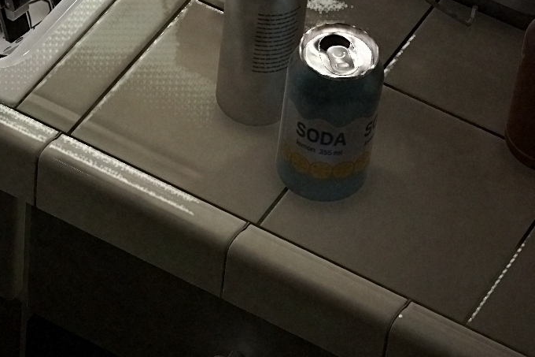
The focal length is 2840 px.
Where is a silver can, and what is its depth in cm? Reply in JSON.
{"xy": [256, 91], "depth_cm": 200.1}
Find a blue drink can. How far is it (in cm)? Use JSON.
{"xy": [321, 135], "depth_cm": 193.1}
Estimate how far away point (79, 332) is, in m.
2.143
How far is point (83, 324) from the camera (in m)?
2.133
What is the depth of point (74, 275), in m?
2.102
